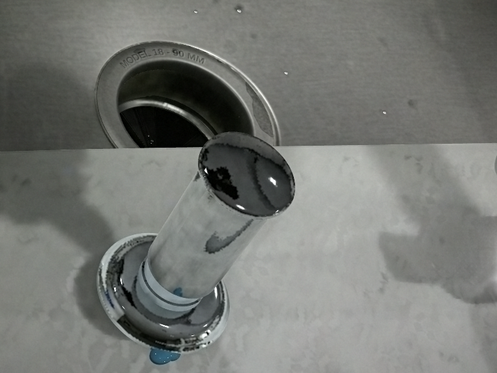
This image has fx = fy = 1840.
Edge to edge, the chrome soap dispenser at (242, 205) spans 1.2 inches.
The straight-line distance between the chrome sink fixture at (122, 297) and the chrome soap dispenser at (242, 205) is 3.0 inches.
